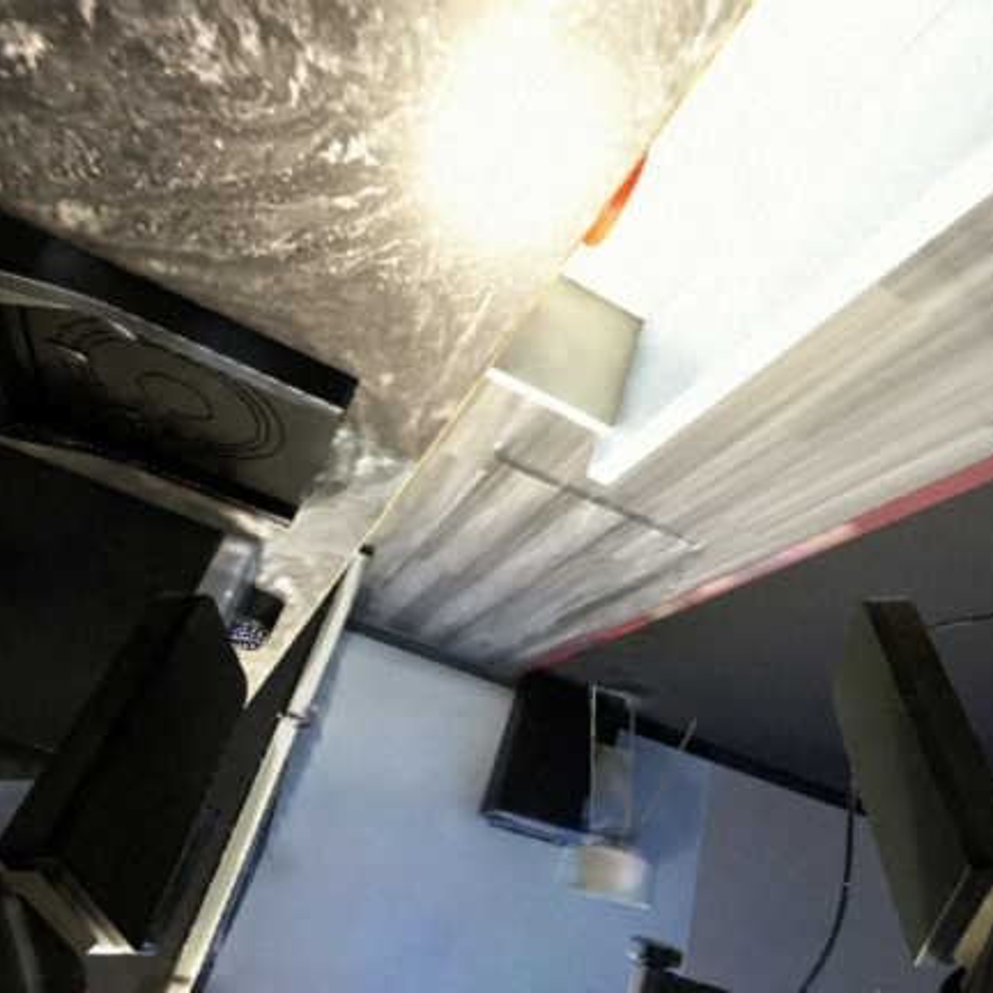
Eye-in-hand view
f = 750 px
the point at x=348, y=42 offset from gripper (L/R): left: 80 millimetres
lateral correction for the point at x=812, y=210: right: 133 millimetres
the point at x=251, y=205 left or right of hand: left
